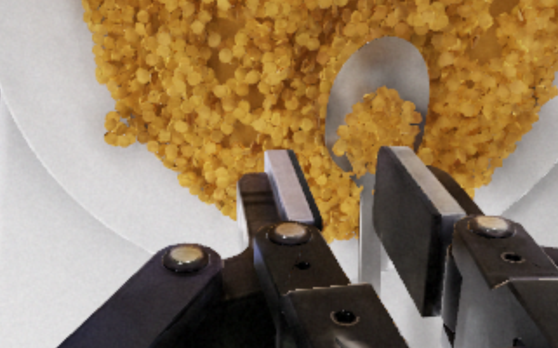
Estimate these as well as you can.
Q: Distance, pixel (550, 225) to the metal spoon near (386, 56), in cm? Answer in a sentence.
A: The distance is about 9.9 centimeters.
Q: What distance separates the metal spoon near (386, 56) from the camera, in cm? Tell me briefly.
A: Depth: 21.3 centimeters.
Q: Not the pixel distance, the real one: how far is pixel (70, 53) from pixel (65, 312), in cm? Tell me briefly.
A: About 10.0 centimeters.
Q: how about pixel (550, 225), is it farther than 10 centimeters from the camera
True or false?
A: true
